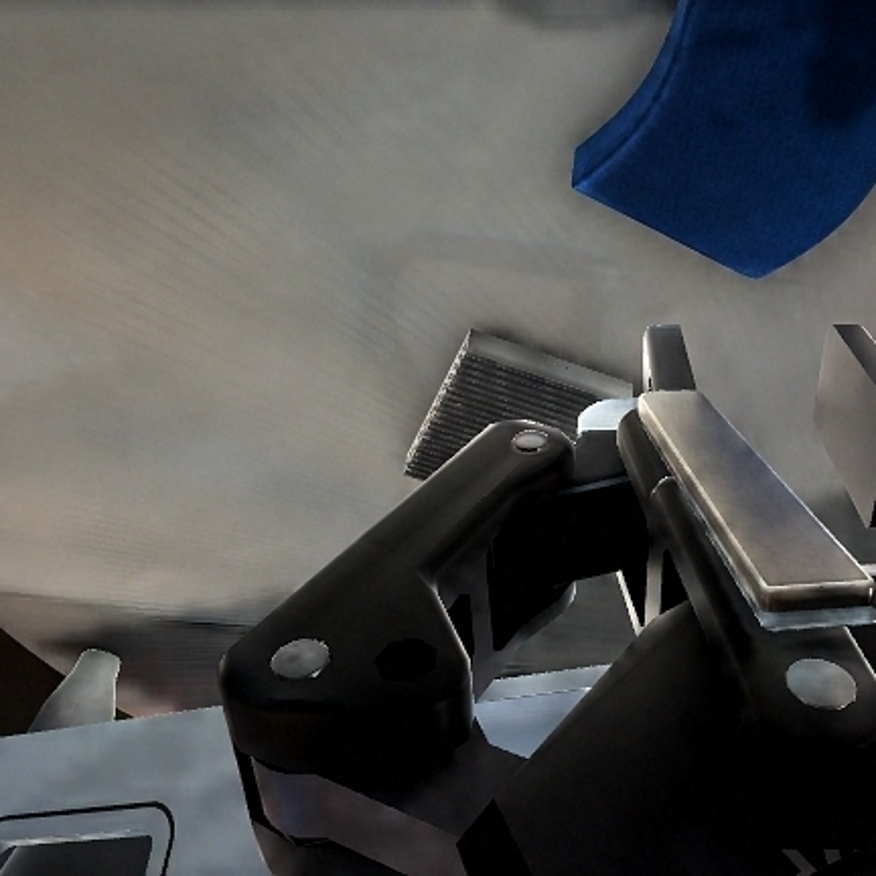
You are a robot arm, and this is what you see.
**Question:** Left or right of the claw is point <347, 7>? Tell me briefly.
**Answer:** In this image, point <347, 7> sits on the gripper's left.

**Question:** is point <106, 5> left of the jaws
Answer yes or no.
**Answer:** yes

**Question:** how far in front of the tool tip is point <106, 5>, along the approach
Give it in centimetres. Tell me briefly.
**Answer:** To be level with point <106, 5>, the gripper must still advance 8.3 centimetres.

